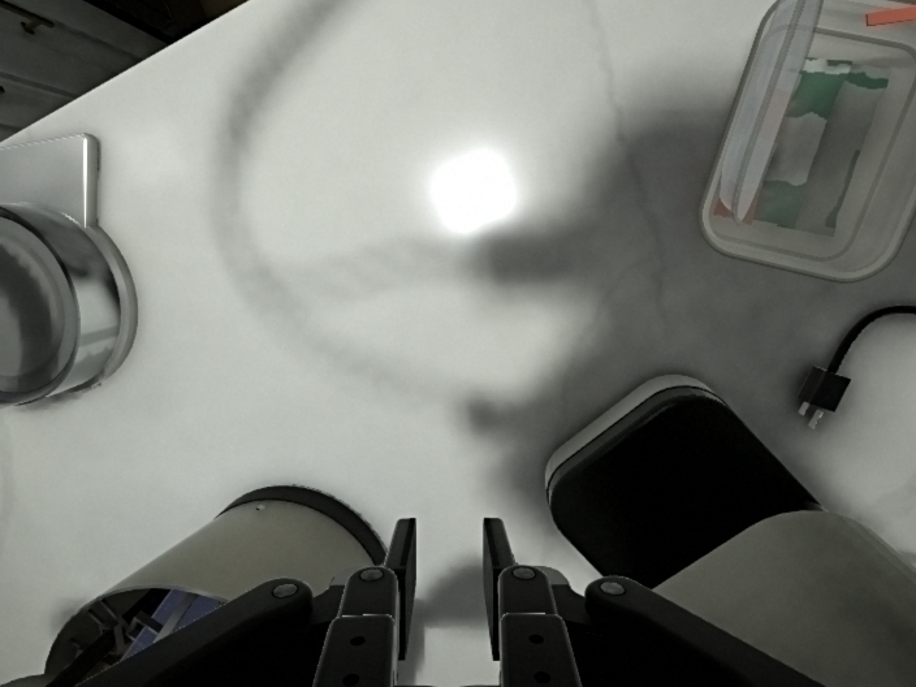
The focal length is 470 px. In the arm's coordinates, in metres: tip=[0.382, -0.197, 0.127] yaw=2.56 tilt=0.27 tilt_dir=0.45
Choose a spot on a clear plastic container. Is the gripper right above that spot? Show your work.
Clear plastic container: pixel (833, 176)
Where the gripper would land: (492, 366)
Offset right in the picture ~ 0.201 m
Offset up in the picture ~ 0.133 m
Picture right, in the arm's axes = (cos(yaw), sin(yaw)) = (cos(2.56), sin(2.56)) = (-0.836, 0.549)
Picture up, in the arm's axes = (-sin(yaw), cos(yaw)) = (-0.549, -0.836)
Move = offset right * picture right + offset up * picture up = 0.201 * (-0.836, 0.549) + 0.133 * (-0.549, -0.836) = (-0.241, -0.001) m
Target = tip + move = (0.382, -0.197) + (-0.241, -0.001) = (0.141, -0.198) m
Distance to move = sqrt((-0.241)**2 + (-0.001)**2) = 0.241 m
Lined up (within 0.02 m)? 0.241 >= 0.02, so no
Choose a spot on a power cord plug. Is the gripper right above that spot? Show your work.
Power cord plug: pixel (832, 390)
Where the gripper would land: (492, 366)
Offset right in the picture ~ 0.224 m
Offset up in the picture ~ -0.002 m
Picture right, in the arm's axes = (cos(yaw), sin(yaw)) = (cos(2.56), sin(2.56)) = (-0.836, 0.549)
Picture up, in the arm's axes = (-sin(yaw), cos(yaw)) = (-0.549, -0.836)
Move = offset right * picture right + offset up * picture up = 0.224 * (-0.836, 0.549) + (-0.002) * (-0.549, -0.836) = (-0.186, 0.125) m
Target = tip + move = (0.382, -0.197) + (-0.186, 0.125) = (0.196, -0.072) m
Distance to move = sqrt((-0.186)**2 + 0.125**2) = 0.224 m
Lined up (within 0.02 m)? 0.224 >= 0.02, so no
